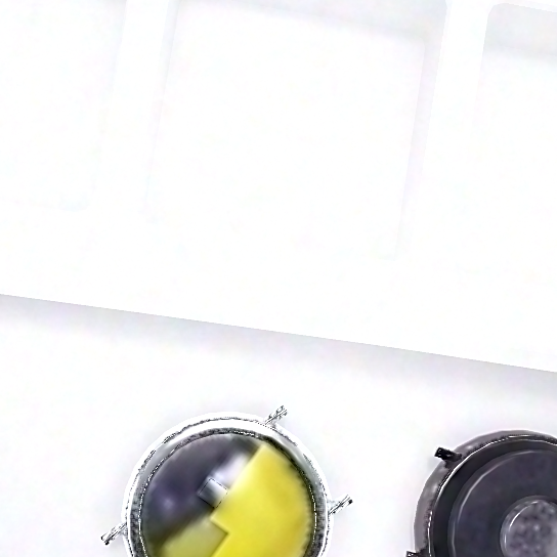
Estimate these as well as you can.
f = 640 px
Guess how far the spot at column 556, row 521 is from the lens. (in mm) 154 mm.
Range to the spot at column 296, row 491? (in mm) 160 mm.
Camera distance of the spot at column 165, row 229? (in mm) 155 mm.
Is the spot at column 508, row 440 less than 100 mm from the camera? No.
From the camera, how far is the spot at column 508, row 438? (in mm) 166 mm.
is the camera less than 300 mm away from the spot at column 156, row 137 Yes.
